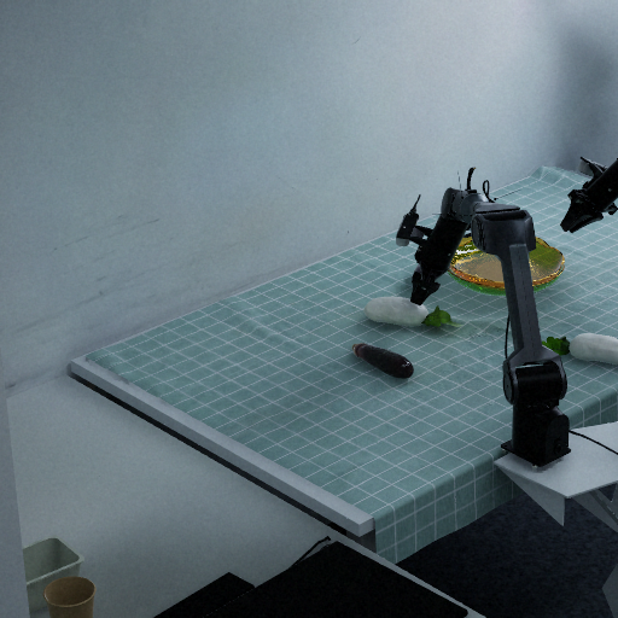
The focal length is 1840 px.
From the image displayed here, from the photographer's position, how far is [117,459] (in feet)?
10.582

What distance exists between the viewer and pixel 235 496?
10.191 feet

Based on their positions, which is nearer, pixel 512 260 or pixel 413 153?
pixel 512 260

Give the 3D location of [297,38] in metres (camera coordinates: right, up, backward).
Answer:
(-0.023, 0.537, -3.652)

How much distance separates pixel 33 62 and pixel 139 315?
1.952 feet

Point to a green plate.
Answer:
(493, 289)

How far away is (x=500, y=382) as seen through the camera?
3387 millimetres

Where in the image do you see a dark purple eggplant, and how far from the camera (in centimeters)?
(375, 355), 342.2 centimeters

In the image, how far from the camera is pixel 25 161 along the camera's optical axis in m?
3.296

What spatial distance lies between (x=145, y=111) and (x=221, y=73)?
0.189 metres

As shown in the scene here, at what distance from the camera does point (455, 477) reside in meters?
3.101

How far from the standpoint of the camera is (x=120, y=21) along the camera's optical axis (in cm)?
333.9

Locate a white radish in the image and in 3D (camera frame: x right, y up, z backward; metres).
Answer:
(394, 308), at (0.165, 0.001, -3.581)

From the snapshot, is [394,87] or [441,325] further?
[394,87]

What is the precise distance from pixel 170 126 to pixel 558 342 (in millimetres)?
839

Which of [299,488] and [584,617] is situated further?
[584,617]

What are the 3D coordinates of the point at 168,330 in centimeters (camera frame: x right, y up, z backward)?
(-27.5, -4.1, -360.5)

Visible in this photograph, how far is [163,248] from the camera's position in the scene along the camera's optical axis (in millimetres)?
3587

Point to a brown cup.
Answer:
(73, 595)

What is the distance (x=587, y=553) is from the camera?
4.211 m

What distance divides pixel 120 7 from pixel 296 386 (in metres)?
0.760
